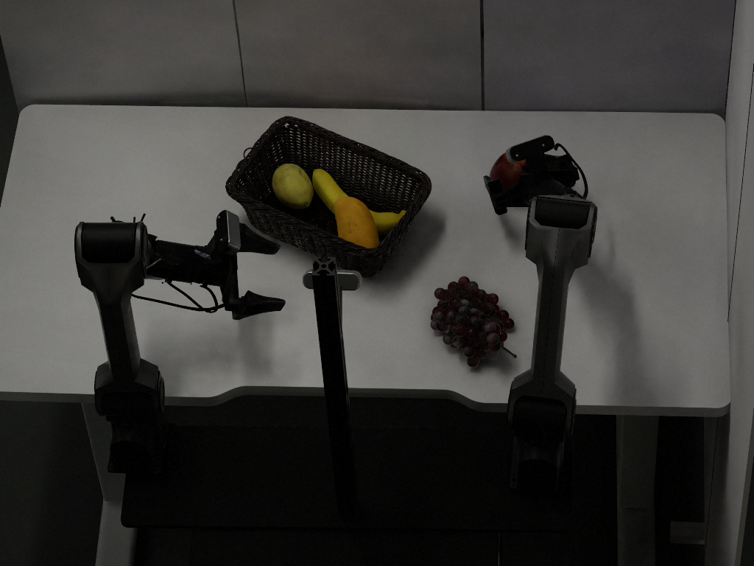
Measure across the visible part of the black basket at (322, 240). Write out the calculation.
Actual size ~ 19.5 cm
Opposite edges: (300, 249), (349, 139)
Size in pixels = sqrt((349 - 300)**2 + (249 - 139)**2) = 120 px
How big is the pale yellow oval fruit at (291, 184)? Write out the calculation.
Actual size ~ 8.1 cm
Opposite edges: (279, 166), (306, 207)
Size in pixels = sqrt((306 - 279)**2 + (207 - 166)**2) = 49 px
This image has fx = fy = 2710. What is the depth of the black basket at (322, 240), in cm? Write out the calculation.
Depth = focal length * actual size / size in pixels = 2710 * 19.5 / 120 = 440.4 cm
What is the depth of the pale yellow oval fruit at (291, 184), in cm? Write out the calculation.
Depth = focal length * actual size / size in pixels = 2710 * 8.1 / 49 = 448.0 cm
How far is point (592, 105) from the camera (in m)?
4.463
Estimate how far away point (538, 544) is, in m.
4.840
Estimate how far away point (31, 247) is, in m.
4.351
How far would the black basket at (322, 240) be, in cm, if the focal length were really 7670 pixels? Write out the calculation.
Depth = focal length * actual size / size in pixels = 7670 * 19.5 / 120 = 1246.4 cm
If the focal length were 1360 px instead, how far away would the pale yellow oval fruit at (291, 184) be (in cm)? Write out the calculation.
Depth = focal length * actual size / size in pixels = 1360 * 8.1 / 49 = 224.8 cm
